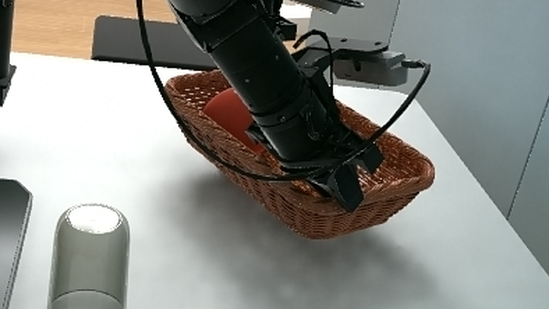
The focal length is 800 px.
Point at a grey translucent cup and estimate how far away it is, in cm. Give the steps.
Location: (78, 255)
Endpoints: (50, 269), (128, 273)
Span in pixels = √((128 - 50)² + (273 - 269)²) = 78 px
True span ≈ 6.3 cm
Distance from the camera = focal length × true span / span in pixels = 800 × 6.3 / 78 = 64.6 cm
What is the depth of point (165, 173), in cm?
94.4
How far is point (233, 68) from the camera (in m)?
0.658
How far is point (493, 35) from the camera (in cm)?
119.5
